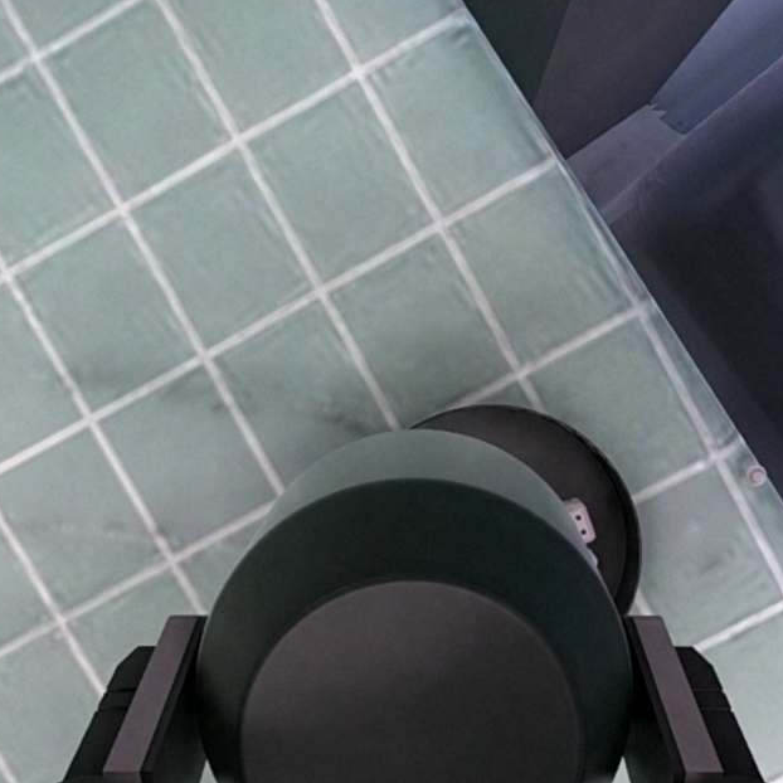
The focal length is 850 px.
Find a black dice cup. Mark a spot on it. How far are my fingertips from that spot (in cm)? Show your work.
Where the fingertips would meet: at (415, 651), depth ~ 15.5 cm
Black dice cup: at (346, 710), depth ~ 11.8 cm
Forward = object depth - fingertip depth = 11.8 - 15.5 = -3.7 cm
Right of the fingertips ~ -0.9 cm
Down from the fingertips ~ -0.1 cm
Total distance = sqrt(forward**2 + right**2 + down**2) = sqrt((-3.7)**2 + (-0.9)**2 + (-0.1)**2) = 3.8 cm
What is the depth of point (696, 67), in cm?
65.4
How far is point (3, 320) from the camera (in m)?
0.247
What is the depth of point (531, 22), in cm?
32.1
